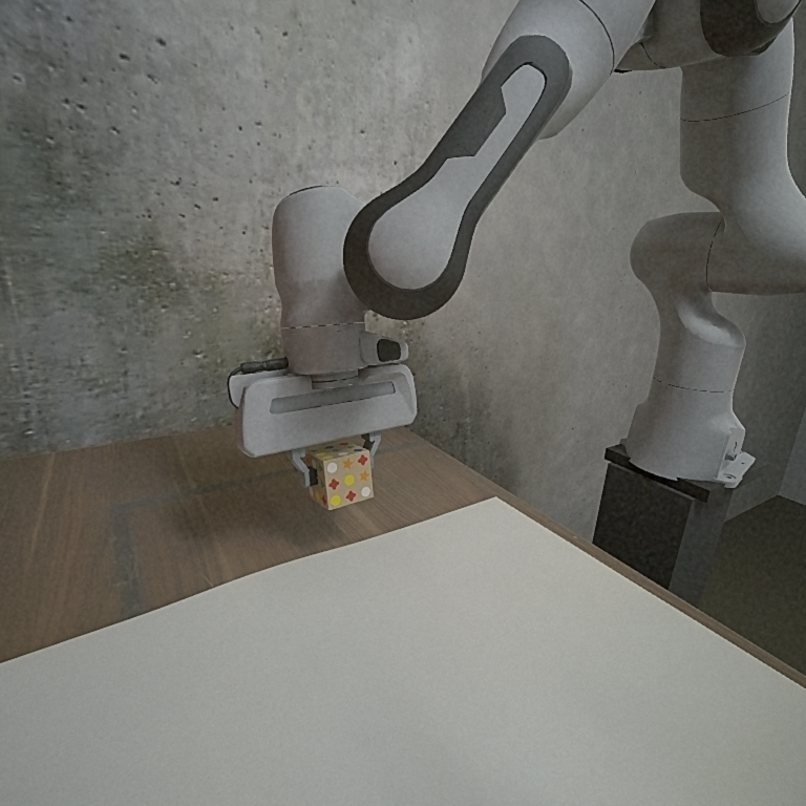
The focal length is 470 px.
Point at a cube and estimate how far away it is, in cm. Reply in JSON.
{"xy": [334, 474], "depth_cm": 48.9}
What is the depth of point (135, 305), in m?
0.747
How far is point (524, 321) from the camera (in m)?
1.208
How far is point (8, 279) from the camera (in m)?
0.658
